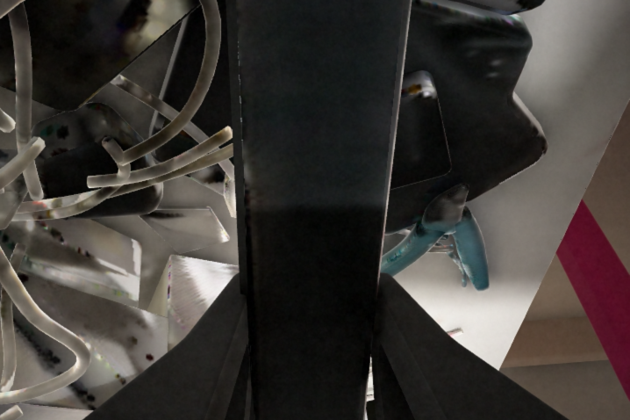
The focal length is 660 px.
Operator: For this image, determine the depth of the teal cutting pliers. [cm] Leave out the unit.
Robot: 25.6
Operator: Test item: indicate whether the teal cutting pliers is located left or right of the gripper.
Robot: right
